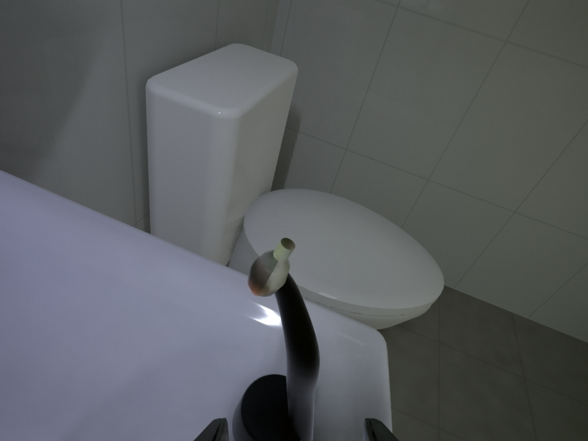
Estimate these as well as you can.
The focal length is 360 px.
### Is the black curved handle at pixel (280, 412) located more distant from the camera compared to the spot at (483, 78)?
Nope

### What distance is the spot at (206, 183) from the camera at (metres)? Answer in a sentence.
The camera sees the spot at (206, 183) at a depth of 0.678 metres.

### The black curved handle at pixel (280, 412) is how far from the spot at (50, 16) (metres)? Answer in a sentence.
The distance from the spot at (50, 16) to the black curved handle at pixel (280, 412) is 0.507 metres.

